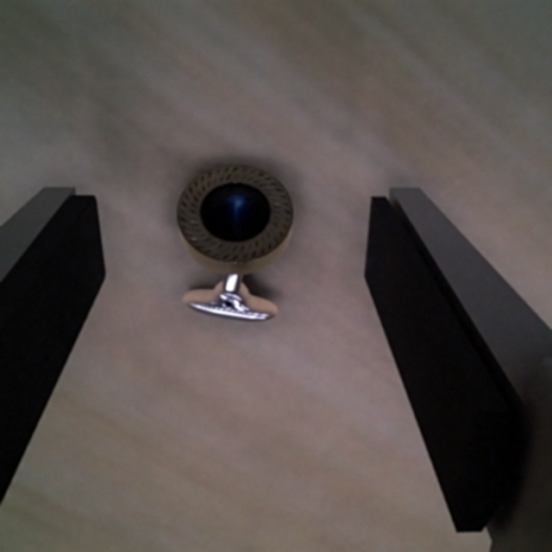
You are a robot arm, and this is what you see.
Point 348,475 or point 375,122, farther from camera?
point 348,475

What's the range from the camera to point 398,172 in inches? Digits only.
4.0

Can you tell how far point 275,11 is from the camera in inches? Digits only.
3.5

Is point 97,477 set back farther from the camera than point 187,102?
yes

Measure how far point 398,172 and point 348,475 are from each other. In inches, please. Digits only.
2.7

